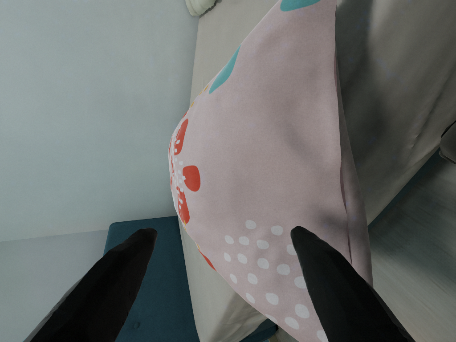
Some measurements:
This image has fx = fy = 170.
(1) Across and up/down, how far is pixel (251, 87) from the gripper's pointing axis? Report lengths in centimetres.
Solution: right 2.6 centimetres, up 9.0 centimetres
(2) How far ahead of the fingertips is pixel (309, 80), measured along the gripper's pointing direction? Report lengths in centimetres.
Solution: 9.6 centimetres
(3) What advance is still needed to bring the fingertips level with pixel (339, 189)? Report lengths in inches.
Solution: 3.2 inches
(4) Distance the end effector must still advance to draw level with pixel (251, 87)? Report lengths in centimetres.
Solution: 11.2 centimetres
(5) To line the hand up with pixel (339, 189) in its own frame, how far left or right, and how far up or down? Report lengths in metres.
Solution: right 0.119 metres, down 0.011 metres
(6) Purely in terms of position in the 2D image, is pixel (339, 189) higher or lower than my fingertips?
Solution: higher
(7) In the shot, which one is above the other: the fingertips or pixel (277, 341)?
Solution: the fingertips
